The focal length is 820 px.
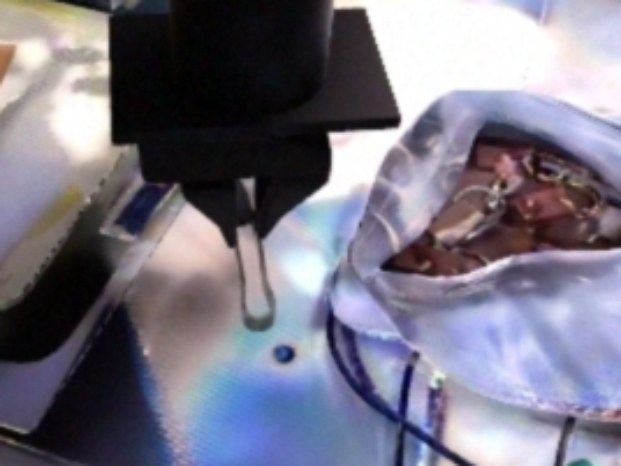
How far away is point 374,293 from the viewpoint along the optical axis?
345 mm

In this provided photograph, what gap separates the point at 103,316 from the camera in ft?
1.221

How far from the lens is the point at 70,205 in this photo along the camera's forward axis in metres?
0.411

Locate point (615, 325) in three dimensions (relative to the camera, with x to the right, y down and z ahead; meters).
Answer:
(0.123, 0.037, 0.327)

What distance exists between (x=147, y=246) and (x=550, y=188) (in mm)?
205

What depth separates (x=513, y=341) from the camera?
33.2 cm

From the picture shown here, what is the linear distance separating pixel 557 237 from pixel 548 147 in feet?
0.213

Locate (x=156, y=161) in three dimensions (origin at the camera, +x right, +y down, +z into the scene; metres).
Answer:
(-0.055, -0.026, 0.293)

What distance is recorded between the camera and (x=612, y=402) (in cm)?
33.5

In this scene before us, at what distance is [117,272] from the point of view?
389 millimetres

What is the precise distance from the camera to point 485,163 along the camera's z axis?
1.375ft

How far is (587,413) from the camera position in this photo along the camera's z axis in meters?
0.338

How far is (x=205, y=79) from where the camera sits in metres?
0.281

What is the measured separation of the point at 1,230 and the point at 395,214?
0.188m

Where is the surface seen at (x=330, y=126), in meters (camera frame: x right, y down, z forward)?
(0.007, -0.038, 0.293)

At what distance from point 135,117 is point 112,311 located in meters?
0.121
